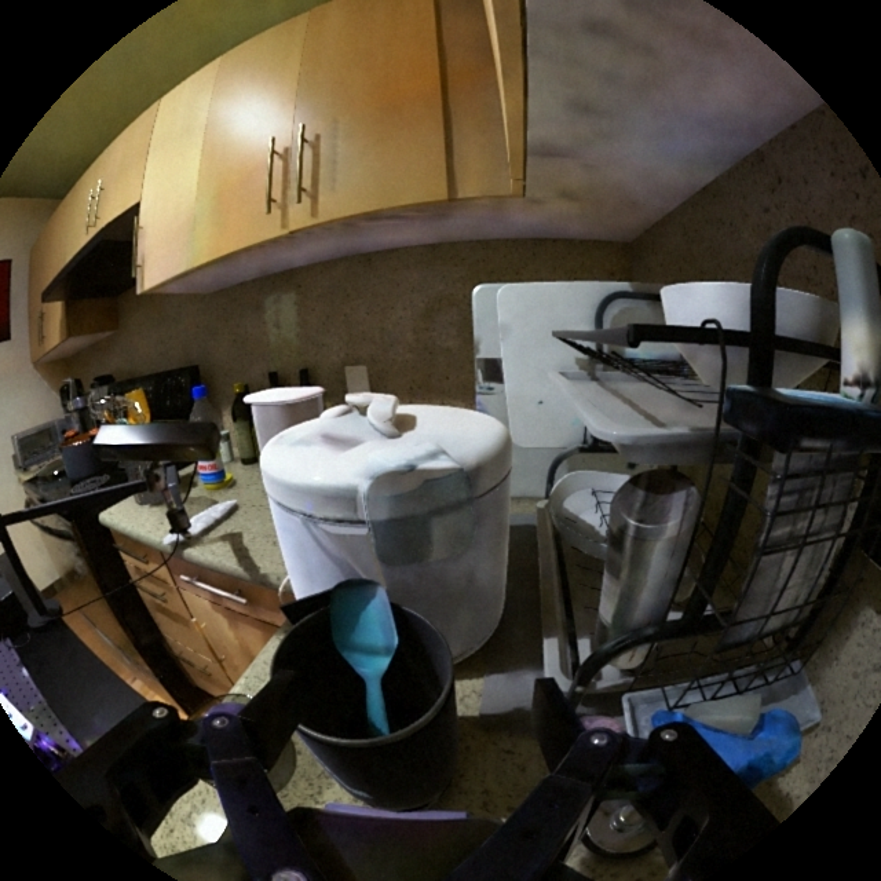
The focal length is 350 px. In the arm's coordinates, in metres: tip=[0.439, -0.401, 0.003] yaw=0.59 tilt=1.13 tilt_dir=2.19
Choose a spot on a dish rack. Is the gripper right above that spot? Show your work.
Dish rack: at (687, 428)
Where the gripper would land: (423, 721)
Error right in the image ≈ 0.151 m
Error up in the image ≈ 0.078 m
Image right, in the arm's axes = (cos(yaw), sin(yaw)) = (cos(0.59), sin(0.59)) = (0.831, 0.556)
Image up, in the arm's axes = (-sin(yaw), cos(yaw)) = (-0.556, 0.831)
Move = error right · image right + error up · image up = 0.151 · (0.831, 0.556) + 0.078 · (-0.556, 0.831) = (0.082, 0.149) m
New position = tip + move = (0.439, -0.401) + (0.082, 0.149) = (0.521, -0.252) m
Length of the move = √(0.082² + 0.149²) = 0.170 m
Lined up (within 0.02 m)? 0.170 ≥ 0.02, so no
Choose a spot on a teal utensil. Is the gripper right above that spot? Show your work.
Teal utensil: at (355, 599)
Where the gripper would land: (423, 721)
Error right in the image ≈ -0.046 m
Error up in the image ≈ 0.084 m
Image right, in the arm's axes = (cos(yaw), sin(yaw)) = (cos(0.59), sin(0.59)) = (0.831, 0.556)
Image up, in the arm's axes = (-sin(yaw), cos(yaw)) = (-0.556, 0.831)
Move = error right · image right + error up · image up = -0.046 · (0.831, 0.556) + 0.084 · (-0.556, 0.831) = (-0.085, 0.044) m
New position = tip + move = (0.439, -0.401) + (-0.085, 0.044) = (0.354, -0.357) m
Length of the move = √((-0.085)² + 0.044²) = 0.096 m
Lined up (within 0.02 m)? 0.096 ≥ 0.02, so no
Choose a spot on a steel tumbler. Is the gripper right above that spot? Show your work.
Steel tumbler: at (647, 560)
Where the gripper would land: (423, 721)
Error right in the image ≈ 0.127 m
Error up in the image ≈ 0.060 m
Image right, in the arm's axes = (cos(yaw), sin(yaw)) = (cos(0.59), sin(0.59)) = (0.831, 0.556)
Image up, in the arm's axes = (-sin(yaw), cos(yaw)) = (-0.556, 0.831)
Move = error right · image right + error up · image up = 0.127 · (0.831, 0.556) + 0.060 · (-0.556, 0.831) = (0.072, 0.120) m
New position = tip + move = (0.439, -0.401) + (0.072, 0.120) = (0.511, -0.281) m
Length of the move = √(0.072² + 0.120²) = 0.140 m
Lined up (within 0.02 m)? 0.140 ≥ 0.02, so no
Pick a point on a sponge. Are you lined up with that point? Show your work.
Sponge: at (719, 716)
Where the gripper would land: (423, 721)
Error right in the image ≈ 0.176 m
Error up in the image ≈ -0.016 m
Image right, in the arm's axes = (cos(yaw), sin(yaw)) = (cos(0.59), sin(0.59)) = (0.831, 0.556)
Image up, in the arm's axes = (-sin(yaw), cos(yaw)) = (-0.556, 0.831)
Move = error right · image right + error up · image up = 0.176 · (0.831, 0.556) + (-0.016) · (-0.556, 0.831) = (0.155, 0.085) m
New position = tip + move = (0.439, -0.401) + (0.155, 0.085) = (0.594, -0.316) m
Length of the move = √(0.155² + 0.085²) = 0.177 m
Lined up (within 0.02 m)? 0.177 ≥ 0.02, so no
